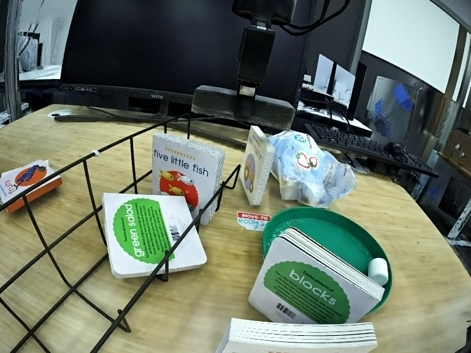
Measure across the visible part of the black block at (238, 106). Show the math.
True size ≈ 12.3 cm
Edges: (193, 97), (293, 117)
Apparent size = √((293 - 193)² + (117 - 97)²) = 102 px
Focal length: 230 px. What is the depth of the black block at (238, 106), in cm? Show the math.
Distance = focal length · true size / apparent size = 230 · 12.3 / 102 = 27.7 cm
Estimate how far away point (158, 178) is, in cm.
28.2
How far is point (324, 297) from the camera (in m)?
0.141
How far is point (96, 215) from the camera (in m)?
0.201
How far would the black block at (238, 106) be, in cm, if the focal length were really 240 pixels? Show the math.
Distance = focal length · true size / apparent size = 240 · 12.3 / 102 = 28.9 cm
